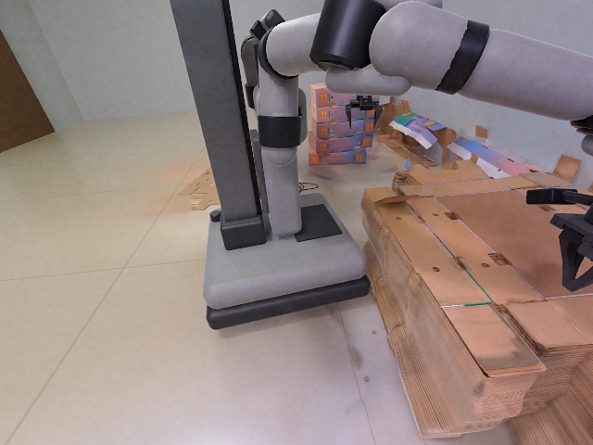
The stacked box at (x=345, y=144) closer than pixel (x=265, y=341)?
no

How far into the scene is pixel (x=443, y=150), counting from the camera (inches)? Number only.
66.2

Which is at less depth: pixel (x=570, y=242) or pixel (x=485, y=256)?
pixel (x=570, y=242)

